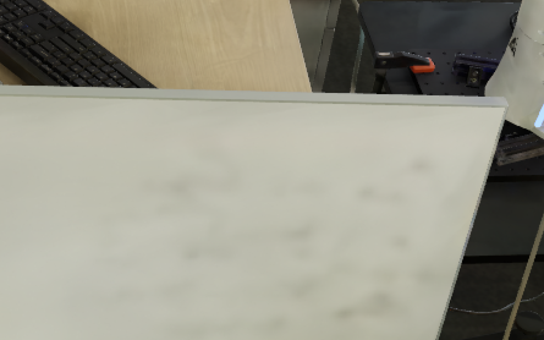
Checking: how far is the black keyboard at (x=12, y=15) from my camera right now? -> 2.63 m
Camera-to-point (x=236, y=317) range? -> 1.93 m
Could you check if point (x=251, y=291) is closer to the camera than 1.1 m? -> no
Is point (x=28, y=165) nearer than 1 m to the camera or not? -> no
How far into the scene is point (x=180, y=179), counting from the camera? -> 1.78 m
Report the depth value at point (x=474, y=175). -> 1.84 m
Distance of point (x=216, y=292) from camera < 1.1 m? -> no
